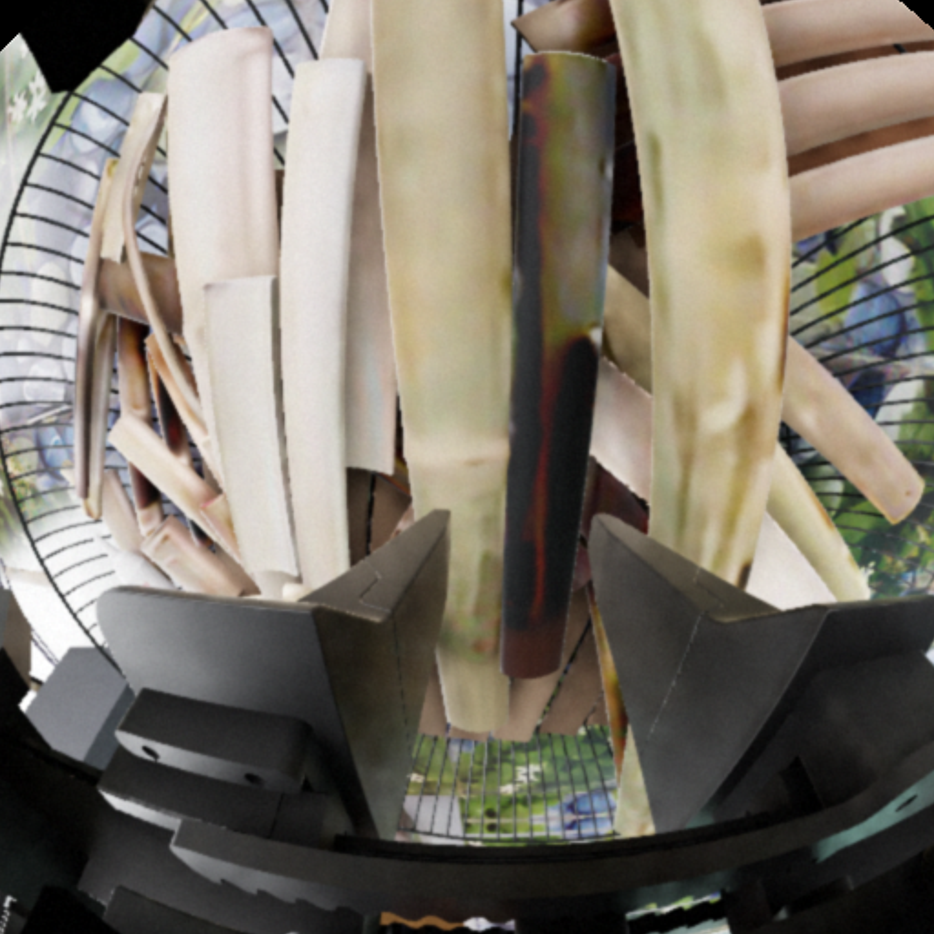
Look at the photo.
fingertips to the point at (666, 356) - right: 3.8 cm, up: 4.2 cm and forward: 1.8 cm
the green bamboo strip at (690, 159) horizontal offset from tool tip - right: 3.8 cm
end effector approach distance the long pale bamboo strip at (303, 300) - 3.0 cm
